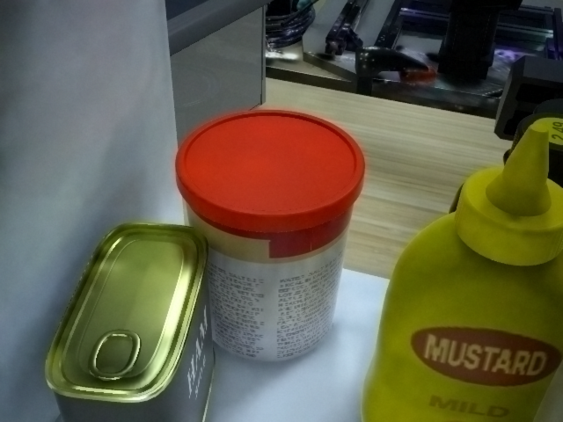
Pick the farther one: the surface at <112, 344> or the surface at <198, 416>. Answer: The surface at <198, 416>.
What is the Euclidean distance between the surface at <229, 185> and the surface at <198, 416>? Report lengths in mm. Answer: 113 mm.
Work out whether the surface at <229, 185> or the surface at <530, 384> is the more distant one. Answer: The surface at <229, 185>.
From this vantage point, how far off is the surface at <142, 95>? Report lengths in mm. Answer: 358 mm.
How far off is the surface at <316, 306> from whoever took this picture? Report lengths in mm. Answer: 352 mm.
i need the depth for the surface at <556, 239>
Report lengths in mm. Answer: 228 mm.
